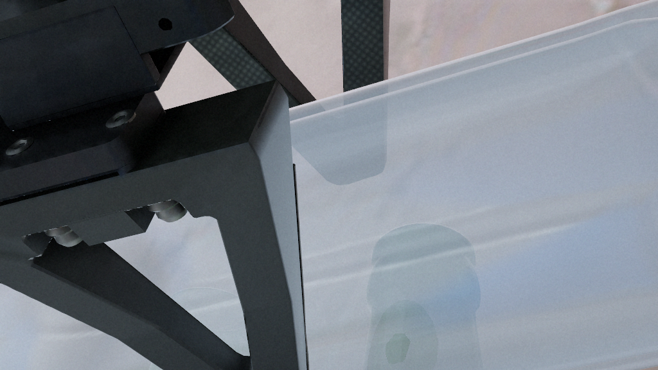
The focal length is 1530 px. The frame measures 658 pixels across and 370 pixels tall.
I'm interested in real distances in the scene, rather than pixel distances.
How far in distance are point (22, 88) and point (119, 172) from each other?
27mm

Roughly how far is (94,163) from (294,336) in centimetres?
5.7

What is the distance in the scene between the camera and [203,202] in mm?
256

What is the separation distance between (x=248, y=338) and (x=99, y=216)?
4.4 cm

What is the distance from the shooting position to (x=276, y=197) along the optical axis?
26.0cm

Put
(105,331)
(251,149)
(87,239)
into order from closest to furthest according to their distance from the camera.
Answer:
(251,149)
(87,239)
(105,331)

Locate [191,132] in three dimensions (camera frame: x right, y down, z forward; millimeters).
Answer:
(-23, -9, 256)

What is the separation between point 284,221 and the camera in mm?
268

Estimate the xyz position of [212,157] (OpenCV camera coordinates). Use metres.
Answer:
(-0.019, -0.005, 0.248)

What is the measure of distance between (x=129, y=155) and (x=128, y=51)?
0.018m

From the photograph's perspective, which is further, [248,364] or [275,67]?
[275,67]

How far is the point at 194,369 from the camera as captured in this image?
11.71 inches

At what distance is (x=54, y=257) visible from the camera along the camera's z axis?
0.918ft

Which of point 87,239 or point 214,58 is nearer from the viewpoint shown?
point 87,239

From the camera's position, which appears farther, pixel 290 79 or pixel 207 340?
pixel 290 79

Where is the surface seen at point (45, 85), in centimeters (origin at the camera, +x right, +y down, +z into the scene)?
(-4.9, -1.7, 26.4)

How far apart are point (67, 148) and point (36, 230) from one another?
0.019 meters

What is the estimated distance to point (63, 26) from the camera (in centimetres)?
25.6

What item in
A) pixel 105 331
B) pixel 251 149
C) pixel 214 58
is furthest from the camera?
pixel 214 58

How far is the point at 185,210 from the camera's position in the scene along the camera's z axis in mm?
264

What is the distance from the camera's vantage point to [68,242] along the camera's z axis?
0.889 ft

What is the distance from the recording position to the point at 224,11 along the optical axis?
0.827 feet
